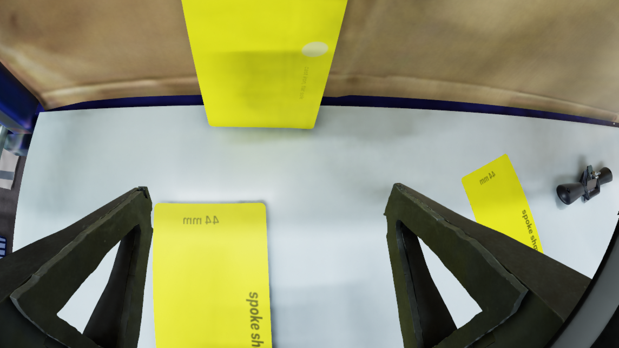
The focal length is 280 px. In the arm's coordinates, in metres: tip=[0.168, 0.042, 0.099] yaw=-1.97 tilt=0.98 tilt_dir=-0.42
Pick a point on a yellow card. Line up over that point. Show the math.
Yellow card: at (218, 260)
Where the gripper would land: (264, 224)
Error right in the image ≈ -0.029 m
Error up in the image ≈ -0.023 m
Image right, in the arm's axes = (cos(yaw), sin(yaw)) = (cos(-1.97), sin(-1.97)) = (-0.389, -0.921)
Image up, in the arm's axes = (-sin(yaw), cos(yaw)) = (0.921, -0.389)
Move = error right * image right + error up * image up = -0.029 * (-0.389, -0.921) + (-0.023) * (0.921, -0.389) = (-0.010, 0.036) m
Target = tip + move = (0.168, 0.042) + (-0.010, 0.036) = (0.158, 0.078) m
Length of the move = sqrt((-0.010)^2 + 0.036^2) = 0.037 m
Lined up already (within 0.02 m)? 0.037 >= 0.02, so no
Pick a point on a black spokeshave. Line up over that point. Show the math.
Black spokeshave: at (578, 190)
Where the gripper would land: (264, 224)
Error right in the image ≈ 0.352 m
Error up in the image ≈ -0.008 m (measured parallel to the ground, though from here the point appears above the landing spot)
Image right, in the arm's axes = (cos(yaw), sin(yaw)) = (cos(-1.97), sin(-1.97)) = (-0.389, -0.921)
Image up, in the arm's axes = (-sin(yaw), cos(yaw)) = (0.921, -0.389)
Move = error right * image right + error up * image up = 0.352 * (-0.389, -0.921) + (-0.008) * (0.921, -0.389) = (-0.144, -0.321) m
Target = tip + move = (0.168, 0.042) + (-0.144, -0.321) = (0.024, -0.279) m
Length of the move = sqrt((-0.144)^2 + (-0.321)^2) = 0.352 m
Lined up already (within 0.02 m)? 0.352 >= 0.02, so no
